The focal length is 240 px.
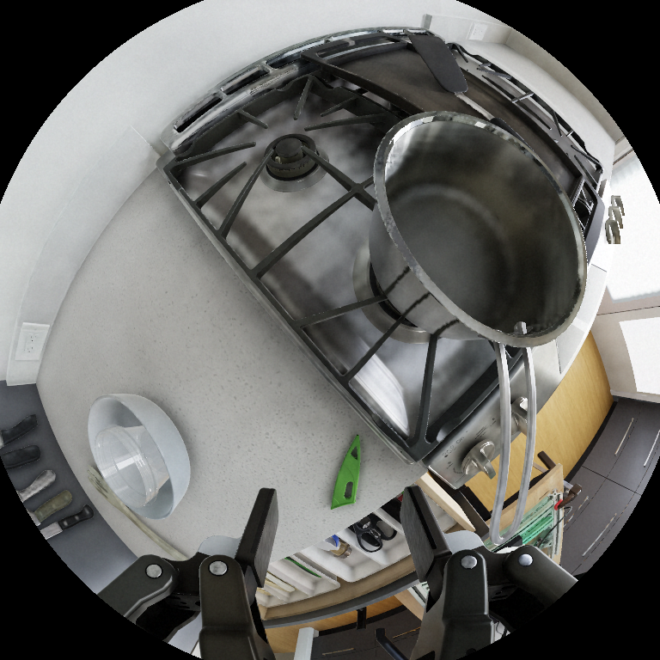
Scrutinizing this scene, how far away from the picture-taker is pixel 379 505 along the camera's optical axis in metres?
0.24

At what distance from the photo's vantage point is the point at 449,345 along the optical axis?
0.908 feet

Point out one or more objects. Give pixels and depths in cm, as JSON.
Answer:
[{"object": "range grate", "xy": [430, 439], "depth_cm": 20.8}, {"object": "green knife cover", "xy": [349, 471], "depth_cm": 24.2}, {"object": "steel saucepan", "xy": [461, 194], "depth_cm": 20.3}, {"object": "open utensil drawer", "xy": [358, 598], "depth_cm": 29.1}, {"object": "range knob", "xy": [477, 455], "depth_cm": 20.4}]

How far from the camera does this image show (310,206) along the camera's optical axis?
0.29 m

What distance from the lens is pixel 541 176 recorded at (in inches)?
4.57

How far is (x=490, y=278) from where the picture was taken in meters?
0.20

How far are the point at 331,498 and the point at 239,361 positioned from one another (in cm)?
19.8

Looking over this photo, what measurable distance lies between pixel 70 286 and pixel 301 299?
503 millimetres

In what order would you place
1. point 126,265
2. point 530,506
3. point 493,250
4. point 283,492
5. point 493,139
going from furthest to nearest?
point 530,506 > point 126,265 > point 283,492 > point 493,250 > point 493,139

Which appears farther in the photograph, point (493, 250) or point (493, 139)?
point (493, 250)

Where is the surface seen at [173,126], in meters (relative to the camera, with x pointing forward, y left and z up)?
(0.230, 0.247, 0.320)

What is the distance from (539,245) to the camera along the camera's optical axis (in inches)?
6.09

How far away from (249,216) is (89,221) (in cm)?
32.1

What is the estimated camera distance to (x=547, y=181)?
0.374 ft

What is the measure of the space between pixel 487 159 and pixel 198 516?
22.01 inches

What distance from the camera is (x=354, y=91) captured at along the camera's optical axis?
0.23 metres

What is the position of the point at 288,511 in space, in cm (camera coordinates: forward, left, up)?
(24.8, 5.3, -23.3)

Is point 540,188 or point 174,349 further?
point 174,349
